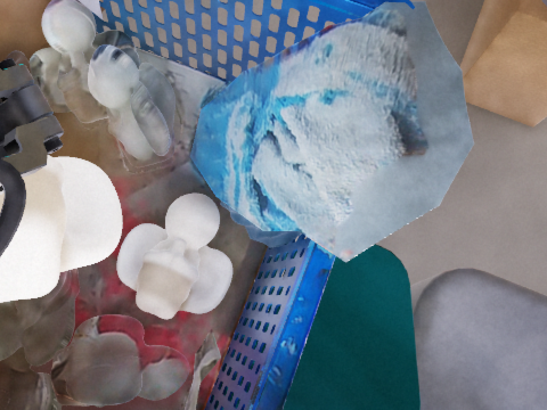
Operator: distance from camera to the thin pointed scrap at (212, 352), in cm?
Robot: 68.3 centimeters, roughly.
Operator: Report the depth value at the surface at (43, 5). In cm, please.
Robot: The camera is 68.8 centimeters from the surface at (43, 5).
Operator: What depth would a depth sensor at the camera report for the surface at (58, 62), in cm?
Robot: It's 70.5 centimeters away.
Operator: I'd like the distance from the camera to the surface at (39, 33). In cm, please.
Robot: About 69.6 centimeters from the camera.
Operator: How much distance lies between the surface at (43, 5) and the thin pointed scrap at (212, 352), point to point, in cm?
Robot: Looks like 34.1 centimeters.
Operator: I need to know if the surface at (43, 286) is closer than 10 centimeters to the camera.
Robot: no
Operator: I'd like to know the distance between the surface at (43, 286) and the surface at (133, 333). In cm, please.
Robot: ~38.9 centimeters
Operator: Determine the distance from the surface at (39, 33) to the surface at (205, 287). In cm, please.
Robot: Close to 27.2 centimeters.
